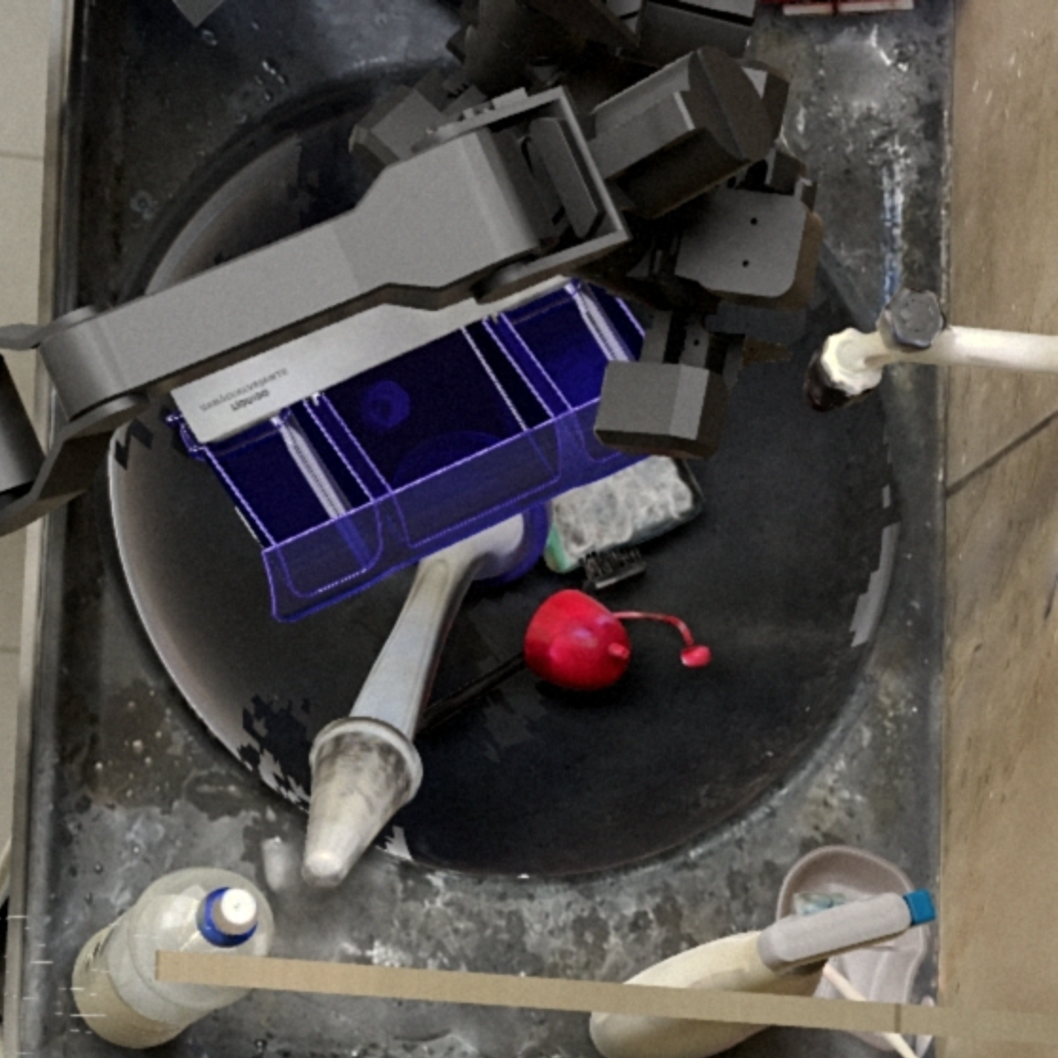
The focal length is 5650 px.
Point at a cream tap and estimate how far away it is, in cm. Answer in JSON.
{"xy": [833, 387], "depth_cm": 276.0}
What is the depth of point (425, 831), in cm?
306.8
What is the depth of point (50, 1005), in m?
2.883
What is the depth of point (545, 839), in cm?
307.3
